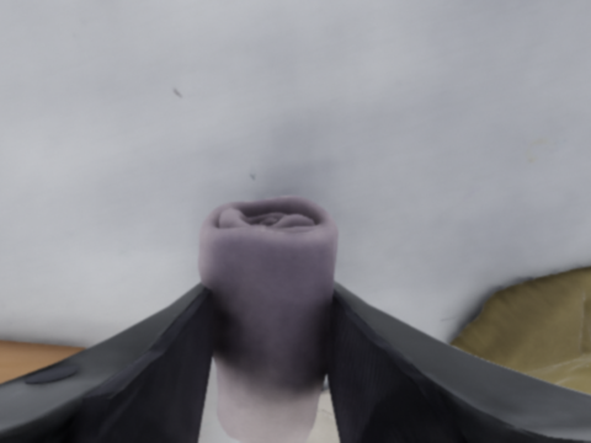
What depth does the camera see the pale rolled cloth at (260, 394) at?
9.7 centimetres or so.

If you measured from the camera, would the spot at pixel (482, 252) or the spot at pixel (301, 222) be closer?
The spot at pixel (301, 222).

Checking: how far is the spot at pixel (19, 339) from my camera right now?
Close to 16.4 centimetres.

